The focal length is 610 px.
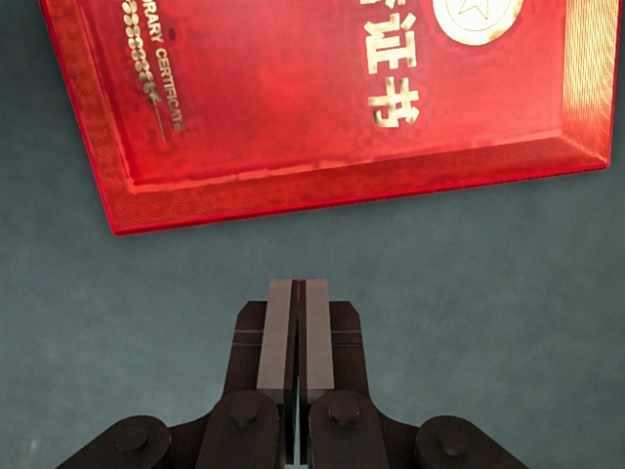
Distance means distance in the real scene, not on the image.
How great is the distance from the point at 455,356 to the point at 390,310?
43 mm

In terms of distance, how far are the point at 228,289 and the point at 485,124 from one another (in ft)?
0.46

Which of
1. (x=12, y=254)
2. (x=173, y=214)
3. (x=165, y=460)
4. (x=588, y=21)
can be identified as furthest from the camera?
(x=12, y=254)

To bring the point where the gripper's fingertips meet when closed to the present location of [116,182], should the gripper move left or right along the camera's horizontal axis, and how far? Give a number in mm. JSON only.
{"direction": "left", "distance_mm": 81}

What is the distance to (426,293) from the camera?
11.32 inches

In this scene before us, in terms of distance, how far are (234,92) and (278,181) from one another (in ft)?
0.14

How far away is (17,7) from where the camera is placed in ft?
0.79

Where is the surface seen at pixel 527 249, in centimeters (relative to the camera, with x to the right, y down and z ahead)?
(9.9, 0.7, 27.7)

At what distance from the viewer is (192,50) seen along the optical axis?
23.7 cm

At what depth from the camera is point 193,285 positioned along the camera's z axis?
290 millimetres

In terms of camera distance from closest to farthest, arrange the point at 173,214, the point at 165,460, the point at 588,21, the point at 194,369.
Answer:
the point at 165,460 → the point at 588,21 → the point at 173,214 → the point at 194,369

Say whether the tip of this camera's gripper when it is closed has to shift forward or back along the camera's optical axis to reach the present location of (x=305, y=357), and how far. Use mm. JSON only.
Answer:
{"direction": "back", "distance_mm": 24}

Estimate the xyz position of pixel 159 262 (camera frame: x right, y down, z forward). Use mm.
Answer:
(-72, 13, 285)

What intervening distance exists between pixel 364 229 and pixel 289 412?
16.6 centimetres

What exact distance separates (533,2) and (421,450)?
0.615 ft

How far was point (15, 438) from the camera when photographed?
332 millimetres

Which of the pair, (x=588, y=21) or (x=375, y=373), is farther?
(x=375, y=373)

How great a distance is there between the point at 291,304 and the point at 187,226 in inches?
5.87

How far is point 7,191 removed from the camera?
273mm

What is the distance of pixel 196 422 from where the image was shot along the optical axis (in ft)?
0.36

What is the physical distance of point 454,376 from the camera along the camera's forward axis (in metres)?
0.31

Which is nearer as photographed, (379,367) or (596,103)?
(596,103)

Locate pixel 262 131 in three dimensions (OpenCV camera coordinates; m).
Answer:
(-0.021, -0.042, 0.249)

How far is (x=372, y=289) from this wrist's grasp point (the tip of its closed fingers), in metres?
0.15

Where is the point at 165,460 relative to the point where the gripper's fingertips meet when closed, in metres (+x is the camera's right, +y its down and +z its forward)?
(-0.021, 0.015, -0.044)

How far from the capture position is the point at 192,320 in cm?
29.8

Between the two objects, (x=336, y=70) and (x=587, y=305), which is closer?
(x=336, y=70)
